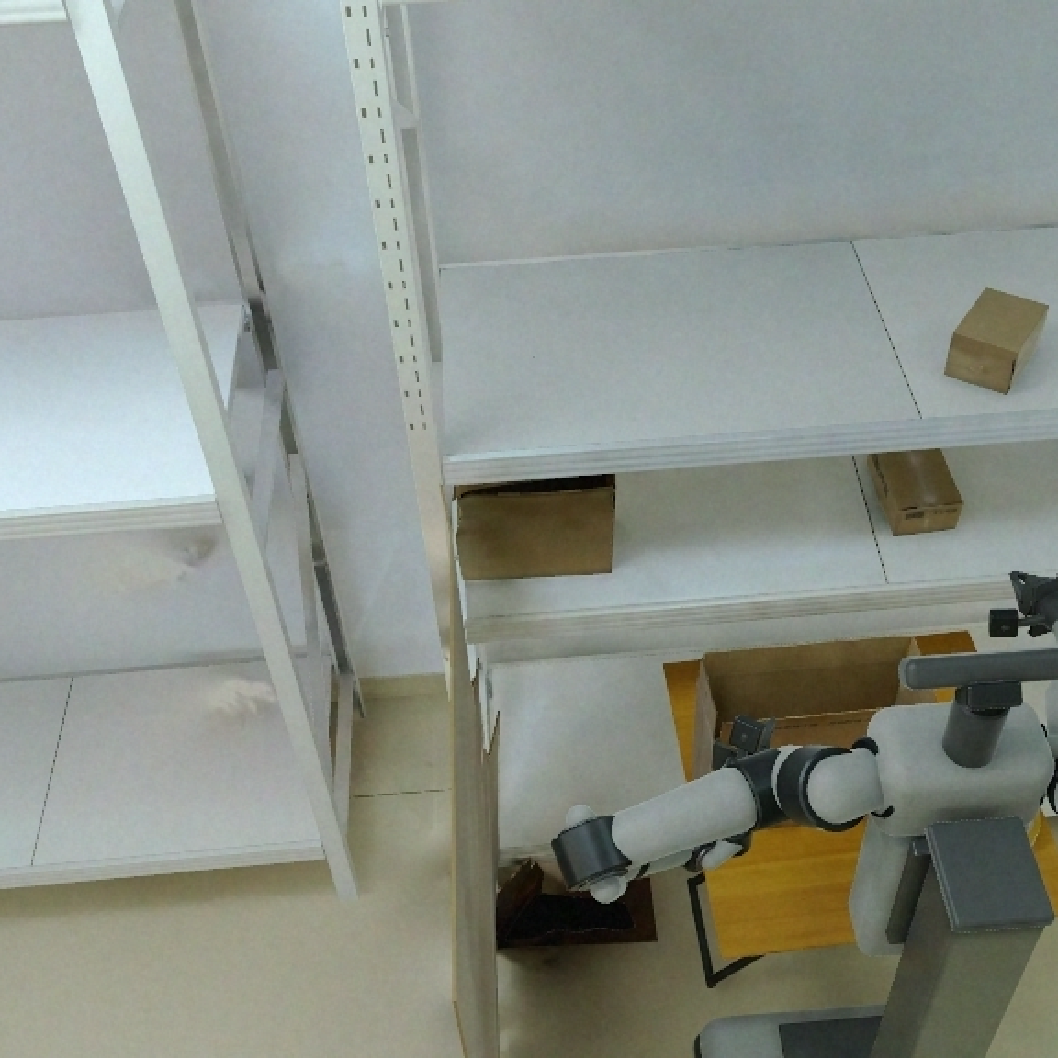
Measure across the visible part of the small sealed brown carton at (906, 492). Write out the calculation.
Actual size ≈ 13.0 cm
Edge pixels: (879, 501), (953, 478)
Apparent size = √((953 - 879)² + (501 - 478)²) = 77 px
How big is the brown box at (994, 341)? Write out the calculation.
Actual size ≈ 15.5 cm
Edge pixels: (979, 387), (1010, 294)
Apparent size = √((1010 - 979)² + (387 - 294)²) = 98 px
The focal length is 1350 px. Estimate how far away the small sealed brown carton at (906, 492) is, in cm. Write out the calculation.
Depth = focal length · actual size / apparent size = 1350 · 13.0 / 77 = 227.9 cm
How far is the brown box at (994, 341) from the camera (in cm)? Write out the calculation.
Depth = focal length · actual size / apparent size = 1350 · 15.5 / 98 = 213.5 cm
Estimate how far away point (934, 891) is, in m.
1.52
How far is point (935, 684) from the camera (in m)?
1.42
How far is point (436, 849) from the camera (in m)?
2.90
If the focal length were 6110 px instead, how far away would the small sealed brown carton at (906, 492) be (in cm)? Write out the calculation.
Depth = focal length · actual size / apparent size = 6110 · 13.0 / 77 = 1031.6 cm
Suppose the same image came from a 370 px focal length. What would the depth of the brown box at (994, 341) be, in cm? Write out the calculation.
Depth = focal length · actual size / apparent size = 370 · 15.5 / 98 = 58.5 cm
